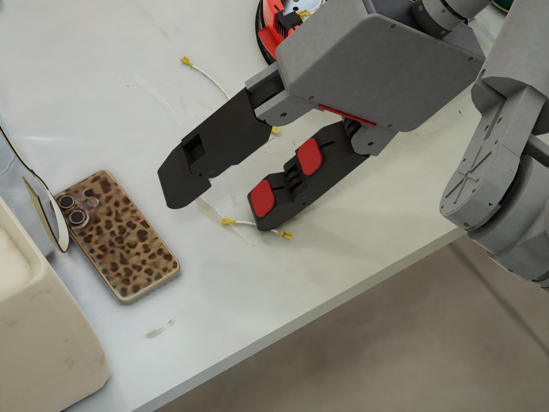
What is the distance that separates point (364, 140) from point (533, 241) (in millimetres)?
349

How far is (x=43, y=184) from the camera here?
1498 mm

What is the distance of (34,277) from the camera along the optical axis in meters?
1.200

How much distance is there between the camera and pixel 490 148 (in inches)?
43.25

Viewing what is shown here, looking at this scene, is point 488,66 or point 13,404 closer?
point 488,66

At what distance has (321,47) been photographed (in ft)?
4.131

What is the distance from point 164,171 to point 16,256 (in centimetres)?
22.1

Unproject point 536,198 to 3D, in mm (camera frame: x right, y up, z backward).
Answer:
(195, 6, -1079)

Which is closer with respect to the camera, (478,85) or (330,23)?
(478,85)

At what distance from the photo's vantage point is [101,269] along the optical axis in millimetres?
1460

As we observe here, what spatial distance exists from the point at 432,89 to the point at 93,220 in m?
0.383

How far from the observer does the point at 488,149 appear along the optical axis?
3.614ft

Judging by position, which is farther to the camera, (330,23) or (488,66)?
(330,23)

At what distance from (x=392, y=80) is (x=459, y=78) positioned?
7.0cm

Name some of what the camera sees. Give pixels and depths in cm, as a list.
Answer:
- leopard print phone [98, 201]: 150.4 cm

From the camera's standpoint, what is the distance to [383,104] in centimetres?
134.6

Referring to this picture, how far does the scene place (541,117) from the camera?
1137 millimetres

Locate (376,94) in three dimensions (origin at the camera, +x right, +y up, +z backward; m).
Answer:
(0.094, 0.103, -1.329)
